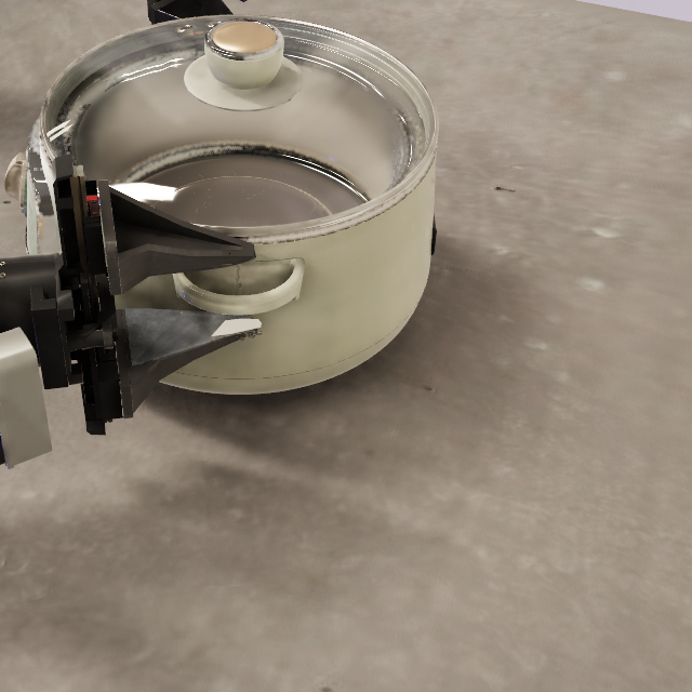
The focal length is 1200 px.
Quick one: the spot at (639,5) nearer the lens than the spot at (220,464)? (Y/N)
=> N
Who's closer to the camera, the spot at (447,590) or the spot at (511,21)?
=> The spot at (447,590)
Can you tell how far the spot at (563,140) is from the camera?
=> 97.6 centimeters
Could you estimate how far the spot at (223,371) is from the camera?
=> 69.6 centimeters
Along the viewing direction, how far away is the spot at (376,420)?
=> 73.3 centimeters
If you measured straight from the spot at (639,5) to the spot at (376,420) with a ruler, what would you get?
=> 131.8 centimeters
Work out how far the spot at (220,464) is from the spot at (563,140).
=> 44.1 centimeters
